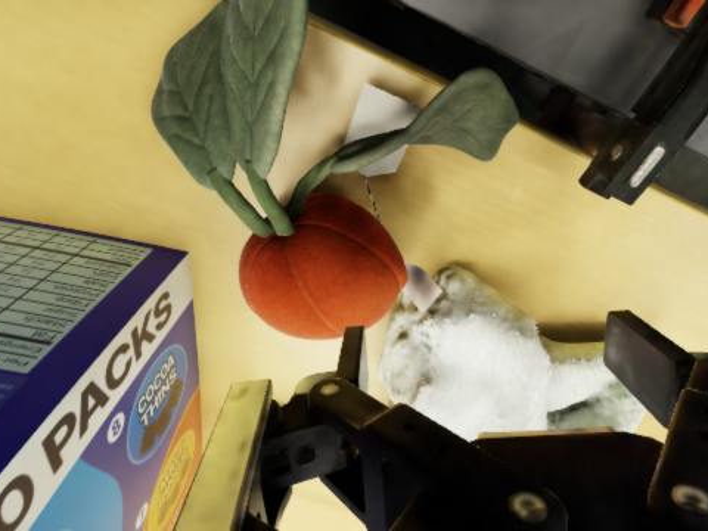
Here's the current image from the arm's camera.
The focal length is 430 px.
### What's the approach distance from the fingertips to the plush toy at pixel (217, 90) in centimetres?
3.7 centimeters

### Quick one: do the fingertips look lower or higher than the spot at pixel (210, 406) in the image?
higher

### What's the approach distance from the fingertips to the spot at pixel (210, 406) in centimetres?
14.4 centimeters

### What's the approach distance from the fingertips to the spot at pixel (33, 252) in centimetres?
7.7 centimeters

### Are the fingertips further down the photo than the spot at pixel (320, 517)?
no

